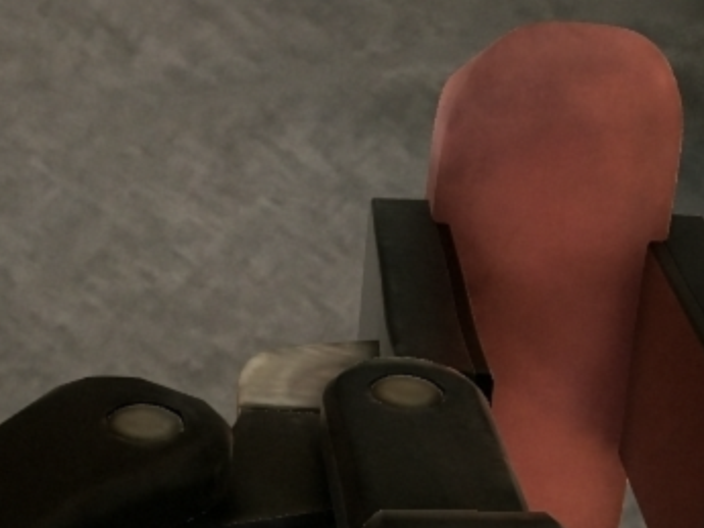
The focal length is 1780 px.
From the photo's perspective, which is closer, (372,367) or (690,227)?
(372,367)

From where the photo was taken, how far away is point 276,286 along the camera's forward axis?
0.697m

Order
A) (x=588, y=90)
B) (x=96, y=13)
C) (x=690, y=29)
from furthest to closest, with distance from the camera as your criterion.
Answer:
(x=690, y=29)
(x=96, y=13)
(x=588, y=90)

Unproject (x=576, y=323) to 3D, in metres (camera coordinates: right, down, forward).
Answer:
(0.020, 0.005, 0.164)

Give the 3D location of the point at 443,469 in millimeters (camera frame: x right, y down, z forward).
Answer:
(6, 13, 115)

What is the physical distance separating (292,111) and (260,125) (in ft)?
0.043

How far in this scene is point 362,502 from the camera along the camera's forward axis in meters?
0.110

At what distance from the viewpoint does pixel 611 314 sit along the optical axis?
0.163 m

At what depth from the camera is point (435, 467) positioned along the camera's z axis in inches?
4.53

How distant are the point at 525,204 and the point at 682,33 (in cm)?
52.3

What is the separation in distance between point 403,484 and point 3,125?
0.553 metres

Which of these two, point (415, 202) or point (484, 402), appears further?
point (415, 202)

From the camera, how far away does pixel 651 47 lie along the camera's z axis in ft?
0.513

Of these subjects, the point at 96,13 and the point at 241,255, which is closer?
the point at 96,13

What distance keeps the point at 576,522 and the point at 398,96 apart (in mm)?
494

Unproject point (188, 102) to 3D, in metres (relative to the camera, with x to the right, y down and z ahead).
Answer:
(-0.060, -0.059, 0.649)

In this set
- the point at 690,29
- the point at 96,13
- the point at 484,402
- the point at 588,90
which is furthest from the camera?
the point at 690,29

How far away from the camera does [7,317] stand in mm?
690

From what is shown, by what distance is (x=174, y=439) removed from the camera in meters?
0.116

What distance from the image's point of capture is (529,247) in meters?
0.161

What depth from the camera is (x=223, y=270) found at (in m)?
0.692

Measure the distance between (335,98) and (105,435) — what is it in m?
0.543
